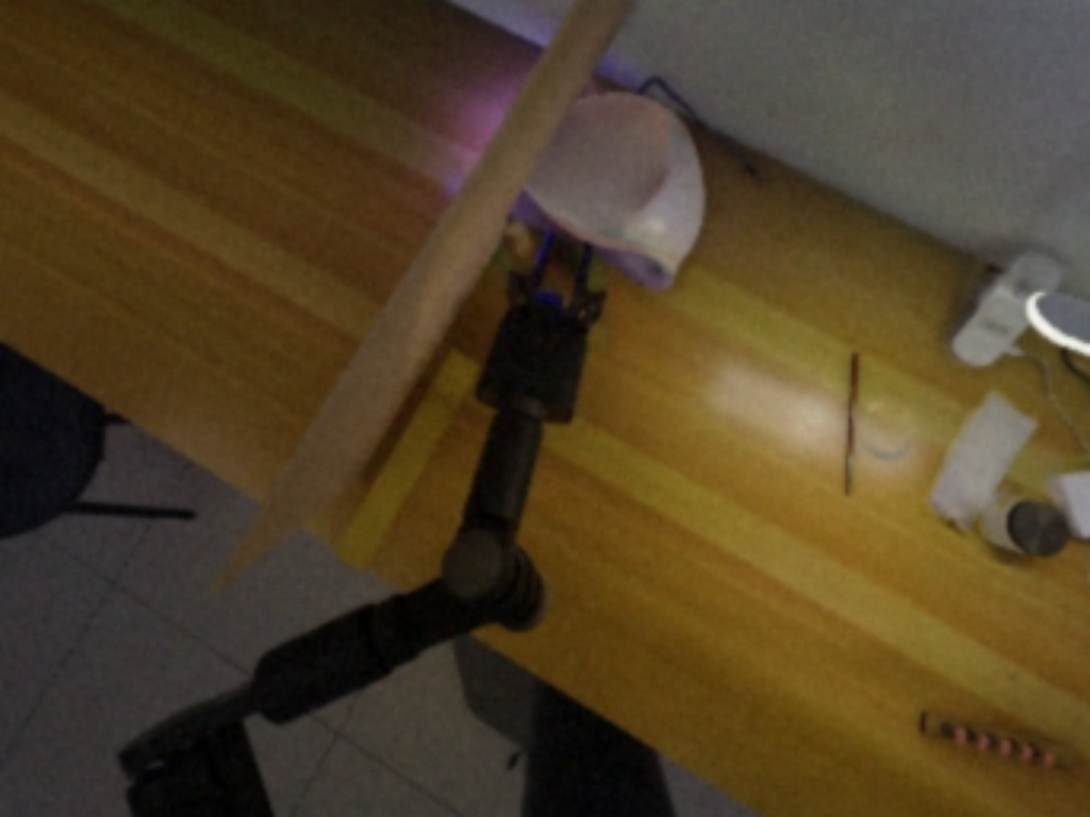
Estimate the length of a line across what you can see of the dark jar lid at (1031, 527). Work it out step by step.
Real size ≈ 5.6 cm
Edge pixels: (1007, 527), (1067, 527)
Size in the image = 1067 − 1007 = 60 px
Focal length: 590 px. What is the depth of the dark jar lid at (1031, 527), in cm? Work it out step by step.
Depth = focal length × real size ÷ size in the image = 590 × 5.6 ÷ 60 = 55.1 cm
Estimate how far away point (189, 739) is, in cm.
47.8
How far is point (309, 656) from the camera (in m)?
0.476
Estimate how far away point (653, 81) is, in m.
0.650
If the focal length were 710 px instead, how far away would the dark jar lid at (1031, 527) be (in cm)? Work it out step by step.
Depth = focal length × real size ÷ size in the image = 710 × 5.6 ÷ 60 = 66.3 cm
